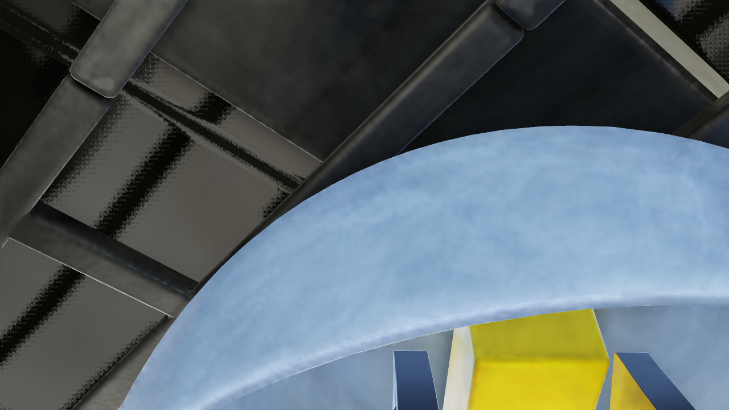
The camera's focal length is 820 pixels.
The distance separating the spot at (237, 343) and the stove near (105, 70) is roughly 7 cm.
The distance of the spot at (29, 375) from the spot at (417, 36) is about 22 cm.
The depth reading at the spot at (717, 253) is 9 cm.
